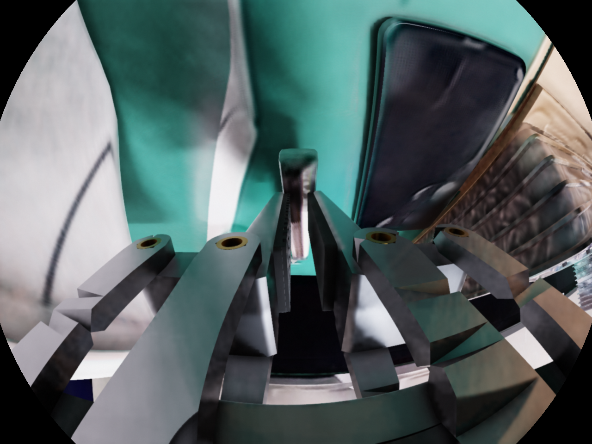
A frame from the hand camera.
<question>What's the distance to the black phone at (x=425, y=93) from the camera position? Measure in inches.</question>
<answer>About 2.7 in</answer>
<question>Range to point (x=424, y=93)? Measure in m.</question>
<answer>About 0.067 m</answer>
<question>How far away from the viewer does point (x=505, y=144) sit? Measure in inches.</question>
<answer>About 3.1 in</answer>
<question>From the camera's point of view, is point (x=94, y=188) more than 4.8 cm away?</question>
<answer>Yes</answer>
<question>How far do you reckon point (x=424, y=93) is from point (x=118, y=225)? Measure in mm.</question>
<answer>About 147 mm</answer>
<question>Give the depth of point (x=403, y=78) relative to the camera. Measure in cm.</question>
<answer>About 6.4 cm</answer>
